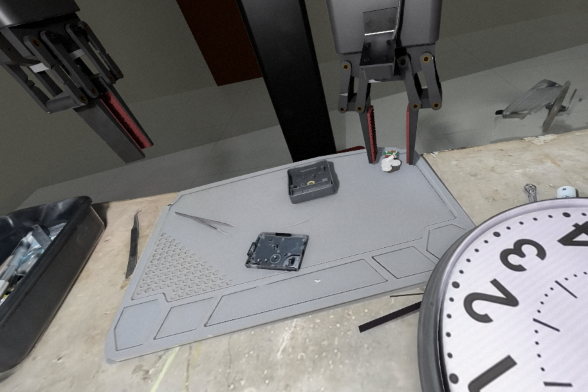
**Question:** The dark grey plastic housing: how wide?
**Answer:** approximately 5.9 cm

**Question:** I'd like to know which is nearer the camera: the dark grey plastic housing or the black plastic back cover.
**Answer:** the black plastic back cover

**Question:** The black tweezers located at (x=135, y=259) is how far from the camera?
**Answer:** approximately 30.8 cm

**Question:** Estimate the true distance between the dark grey plastic housing located at (x=317, y=171) and the black plastic back cover located at (x=285, y=253).
**Answer:** approximately 12.7 cm

